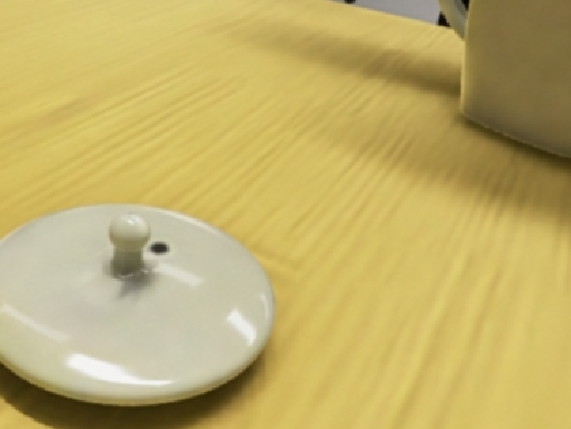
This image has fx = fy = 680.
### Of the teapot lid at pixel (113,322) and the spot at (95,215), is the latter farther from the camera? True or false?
true

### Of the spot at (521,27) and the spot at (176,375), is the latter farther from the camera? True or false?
false

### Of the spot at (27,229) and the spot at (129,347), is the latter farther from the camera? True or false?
false

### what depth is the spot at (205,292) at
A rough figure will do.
12 cm

